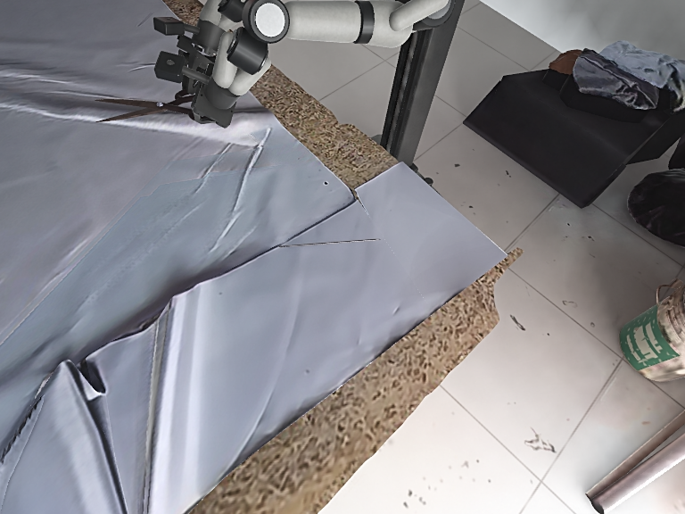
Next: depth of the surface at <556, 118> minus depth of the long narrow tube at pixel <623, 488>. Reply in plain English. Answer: The distance from the camera to the surface at <556, 118> minus the distance to the long narrow tube at pixel <623, 488> comes out to 0.5 metres.
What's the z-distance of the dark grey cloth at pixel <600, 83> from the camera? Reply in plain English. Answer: The dark grey cloth at pixel <600, 83> sits 1.8 metres from the camera.
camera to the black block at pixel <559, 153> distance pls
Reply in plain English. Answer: Relative to the camera, the black block at pixel <559, 153> sits at a depth of 2.0 metres.
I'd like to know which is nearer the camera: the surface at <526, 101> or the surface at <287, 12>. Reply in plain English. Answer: Between the surface at <526, 101> and the surface at <287, 12>, the one closer to the camera is the surface at <287, 12>.
